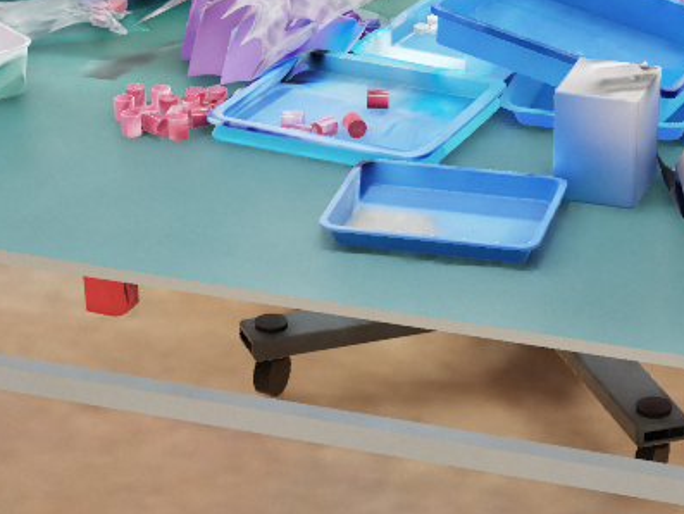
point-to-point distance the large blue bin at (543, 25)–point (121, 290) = 1.26 metres
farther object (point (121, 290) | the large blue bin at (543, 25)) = Point (121, 290)
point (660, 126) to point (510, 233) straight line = 0.35 metres
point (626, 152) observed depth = 3.69 metres
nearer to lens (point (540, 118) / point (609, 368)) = Point (540, 118)
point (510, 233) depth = 3.65 metres
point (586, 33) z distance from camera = 4.10 metres
